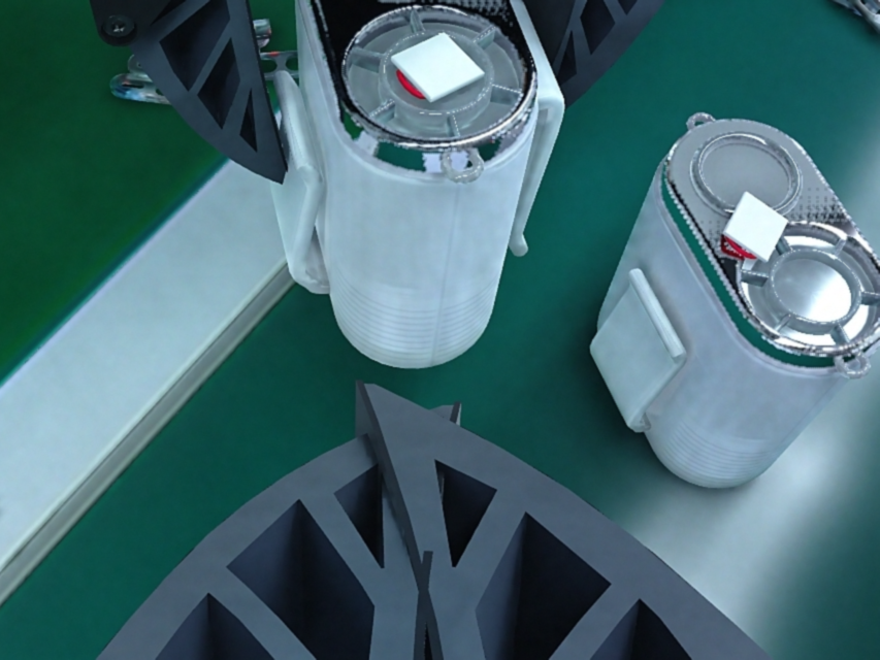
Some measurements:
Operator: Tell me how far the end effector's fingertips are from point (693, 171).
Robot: 170 mm
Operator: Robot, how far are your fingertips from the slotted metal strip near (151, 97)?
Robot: 282 mm
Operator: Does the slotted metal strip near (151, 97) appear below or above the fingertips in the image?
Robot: Above
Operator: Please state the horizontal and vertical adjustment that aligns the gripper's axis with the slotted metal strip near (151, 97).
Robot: Left by 73 mm; down by 38 mm
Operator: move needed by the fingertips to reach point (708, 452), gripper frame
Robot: Right by 87 mm; down by 97 mm; forward by 145 mm
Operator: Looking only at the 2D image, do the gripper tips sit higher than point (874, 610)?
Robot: Yes
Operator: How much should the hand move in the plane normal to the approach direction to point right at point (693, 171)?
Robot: Right by 75 mm; down by 23 mm
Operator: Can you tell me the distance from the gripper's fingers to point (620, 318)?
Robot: 188 mm
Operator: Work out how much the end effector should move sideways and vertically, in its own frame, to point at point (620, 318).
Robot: Right by 65 mm; down by 68 mm
